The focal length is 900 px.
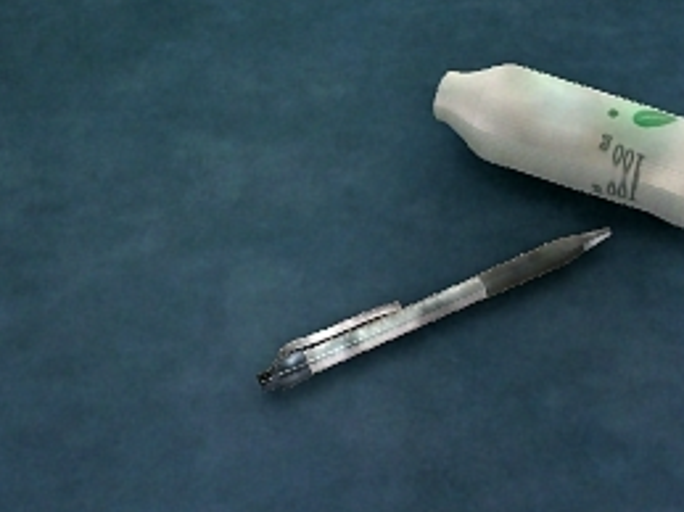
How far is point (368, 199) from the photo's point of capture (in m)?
0.373

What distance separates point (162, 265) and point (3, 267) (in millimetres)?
67

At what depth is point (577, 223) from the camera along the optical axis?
0.350m

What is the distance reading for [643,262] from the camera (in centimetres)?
33.4

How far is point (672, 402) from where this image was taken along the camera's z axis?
0.300 metres

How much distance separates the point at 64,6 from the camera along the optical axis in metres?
0.480

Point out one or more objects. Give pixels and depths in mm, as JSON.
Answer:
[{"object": "silver pen", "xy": [503, 281], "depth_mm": 330}, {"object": "white bottle", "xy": [616, 149], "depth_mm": 324}]

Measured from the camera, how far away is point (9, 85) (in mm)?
448

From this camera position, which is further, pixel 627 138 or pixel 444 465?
pixel 627 138

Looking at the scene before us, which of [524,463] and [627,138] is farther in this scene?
[627,138]

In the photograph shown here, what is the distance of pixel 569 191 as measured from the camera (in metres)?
0.360

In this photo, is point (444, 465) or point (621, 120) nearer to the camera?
point (444, 465)

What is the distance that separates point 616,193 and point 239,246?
0.150 m

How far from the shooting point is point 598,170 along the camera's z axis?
32.9cm

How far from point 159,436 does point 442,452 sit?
0.326 feet

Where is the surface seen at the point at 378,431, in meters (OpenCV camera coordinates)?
(0.013, 0.060, 0.310)

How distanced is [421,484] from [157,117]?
0.216 m

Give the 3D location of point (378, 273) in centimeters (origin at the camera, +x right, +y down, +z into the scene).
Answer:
(1.5, 0.7, 35.0)
